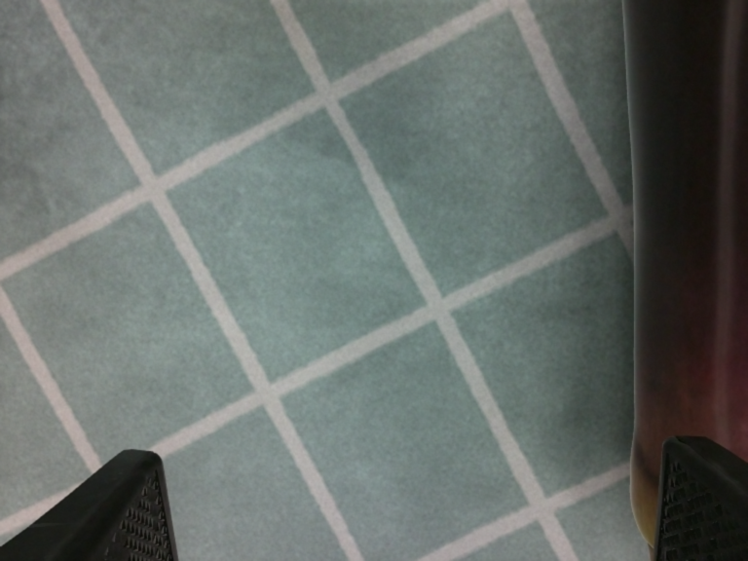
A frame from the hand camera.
Prompt: In order to align with pixel [206, 113], should the arm translate left or right?
[A] right [B] left
Response: [B]

Prompt: how do i move the hand so it points straight at pixel [237, 163], left/right and up/down
[A] 3.4 cm right and 3.5 cm up [B] 3.4 cm left and 3.5 cm up [C] 3.4 cm right and 3.5 cm down [D] 3.4 cm left and 3.5 cm down
Response: [B]

Prompt: What distance along the pointing axis separates the jaws from pixel [76, 280]?
[A] 60.1 cm [B] 27.7 cm [C] 12.7 cm [D] 5.9 cm
Response: [D]

